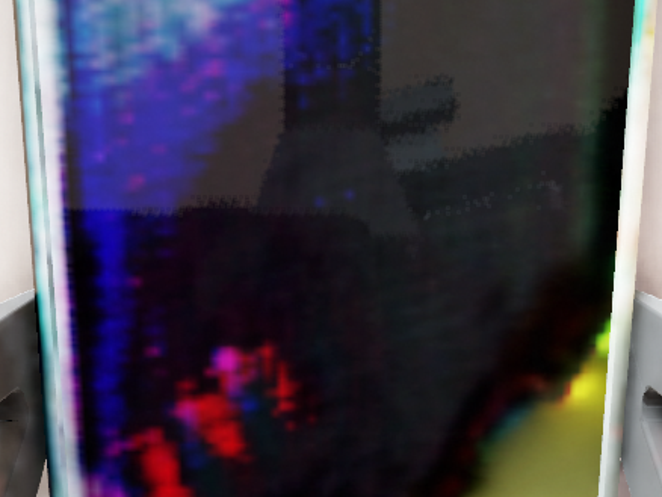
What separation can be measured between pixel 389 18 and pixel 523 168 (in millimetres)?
25

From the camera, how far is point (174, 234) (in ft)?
0.317

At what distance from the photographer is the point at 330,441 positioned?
0.103 m

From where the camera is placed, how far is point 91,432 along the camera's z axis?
10.2 centimetres

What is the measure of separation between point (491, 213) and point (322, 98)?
2.6cm

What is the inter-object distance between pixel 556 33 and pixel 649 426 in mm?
51

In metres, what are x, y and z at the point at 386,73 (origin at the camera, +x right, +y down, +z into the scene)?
(0.007, -0.021, 0.093)

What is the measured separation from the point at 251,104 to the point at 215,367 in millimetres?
35

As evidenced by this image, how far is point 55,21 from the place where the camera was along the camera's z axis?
0.299 feet

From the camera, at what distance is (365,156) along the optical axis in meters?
0.095

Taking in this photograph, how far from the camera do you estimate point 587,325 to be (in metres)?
0.099

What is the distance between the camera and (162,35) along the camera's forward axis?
0.091 meters

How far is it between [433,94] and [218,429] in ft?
0.171

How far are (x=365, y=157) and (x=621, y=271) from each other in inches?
1.41

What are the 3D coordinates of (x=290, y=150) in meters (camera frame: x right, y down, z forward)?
(-0.005, -0.012, 0.094)

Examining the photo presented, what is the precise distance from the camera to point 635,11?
0.091 metres

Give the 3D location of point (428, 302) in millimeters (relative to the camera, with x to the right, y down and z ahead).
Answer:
(13, 7, 99)

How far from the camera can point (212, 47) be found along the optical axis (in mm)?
92
